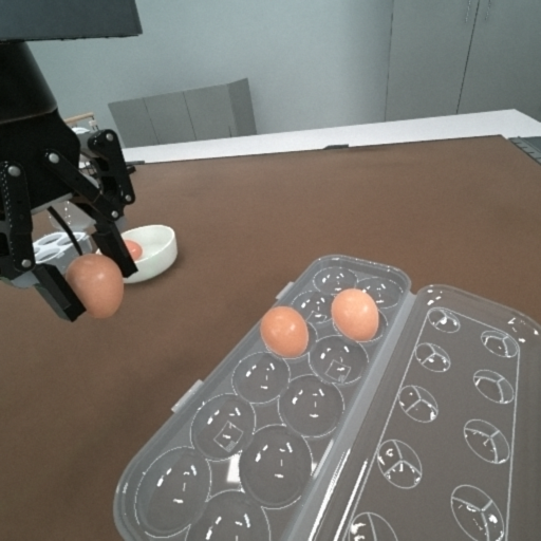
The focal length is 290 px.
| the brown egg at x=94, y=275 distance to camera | 229 millimetres |
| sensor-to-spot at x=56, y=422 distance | 266 millimetres |
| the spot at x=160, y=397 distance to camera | 270 millimetres |
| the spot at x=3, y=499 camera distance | 220 millimetres |
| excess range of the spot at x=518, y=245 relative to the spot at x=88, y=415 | 102 millimetres |
